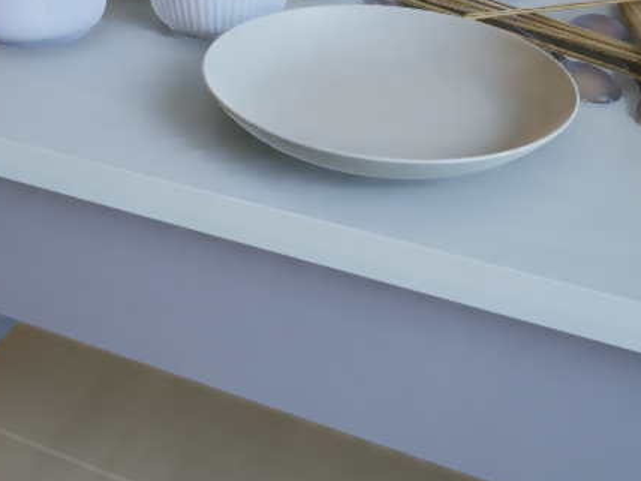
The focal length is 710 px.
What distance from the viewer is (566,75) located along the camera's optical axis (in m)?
0.382

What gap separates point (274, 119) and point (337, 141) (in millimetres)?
38

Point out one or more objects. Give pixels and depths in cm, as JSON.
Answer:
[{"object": "white bowl", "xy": [45, 0], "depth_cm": 41.5}, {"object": "cream plate", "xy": [488, 116], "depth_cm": 39.2}, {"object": "metal spoon", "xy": [593, 21], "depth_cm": 51.3}]

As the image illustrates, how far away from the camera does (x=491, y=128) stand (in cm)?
38.1

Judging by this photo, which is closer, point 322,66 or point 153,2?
point 322,66

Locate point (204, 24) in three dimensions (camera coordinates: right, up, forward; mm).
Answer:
(-75, 139, 452)

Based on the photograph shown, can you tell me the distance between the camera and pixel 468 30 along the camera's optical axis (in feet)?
1.443

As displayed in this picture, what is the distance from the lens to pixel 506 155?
1.020ft

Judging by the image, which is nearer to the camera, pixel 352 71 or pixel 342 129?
pixel 342 129

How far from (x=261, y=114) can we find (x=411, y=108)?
8.3cm

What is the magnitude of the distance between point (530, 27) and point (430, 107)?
0.450 feet

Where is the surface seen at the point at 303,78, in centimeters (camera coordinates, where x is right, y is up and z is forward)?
(-1.0, 9.5, 41.7)

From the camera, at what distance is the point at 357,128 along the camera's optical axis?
0.372m

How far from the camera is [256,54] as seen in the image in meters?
0.416

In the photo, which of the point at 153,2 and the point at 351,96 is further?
the point at 153,2

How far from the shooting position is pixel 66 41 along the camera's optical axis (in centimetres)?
45.2

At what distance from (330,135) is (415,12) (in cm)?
13.6

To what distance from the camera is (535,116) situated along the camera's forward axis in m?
0.378
